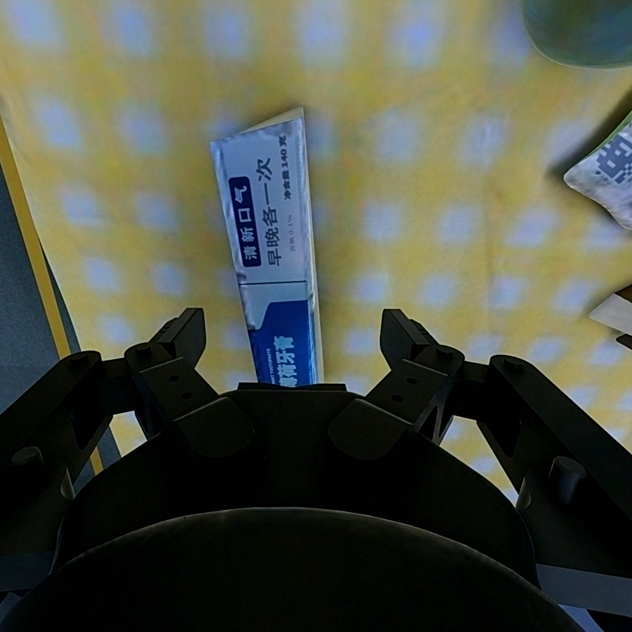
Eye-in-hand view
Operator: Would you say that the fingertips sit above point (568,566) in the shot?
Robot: Yes.
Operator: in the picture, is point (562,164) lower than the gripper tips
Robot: No.
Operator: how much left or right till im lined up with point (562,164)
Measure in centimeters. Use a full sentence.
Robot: Centering the tool tip on point (562,164) calls for a sideways translation of 18.0 cm right.
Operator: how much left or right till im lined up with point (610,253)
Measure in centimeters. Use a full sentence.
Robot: Centering the tool tip on point (610,253) calls for a sideways translation of 24.1 cm right.
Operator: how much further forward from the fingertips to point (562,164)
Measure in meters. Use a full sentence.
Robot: Looking down the gripper's axis, the fingertips are behind point (562,164) by 0.084 m.
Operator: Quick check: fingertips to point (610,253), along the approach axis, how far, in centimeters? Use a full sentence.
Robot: The along-axis distance from the fingertips to point (610,253) works out to 9.5 cm.
